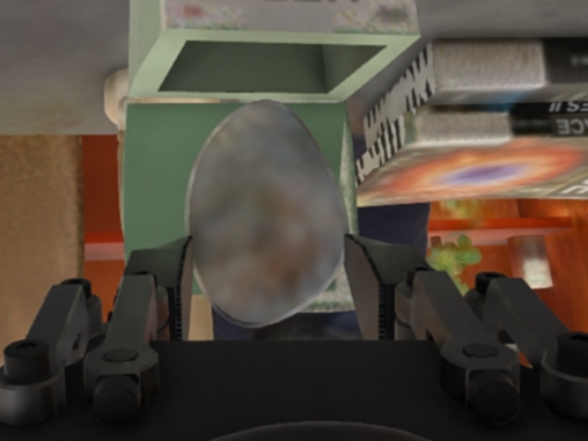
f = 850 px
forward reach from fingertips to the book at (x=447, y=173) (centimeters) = 31.6
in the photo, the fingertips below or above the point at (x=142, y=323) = above
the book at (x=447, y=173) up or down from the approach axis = down
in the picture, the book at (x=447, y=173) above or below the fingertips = above
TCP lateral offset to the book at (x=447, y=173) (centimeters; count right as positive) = +13.1
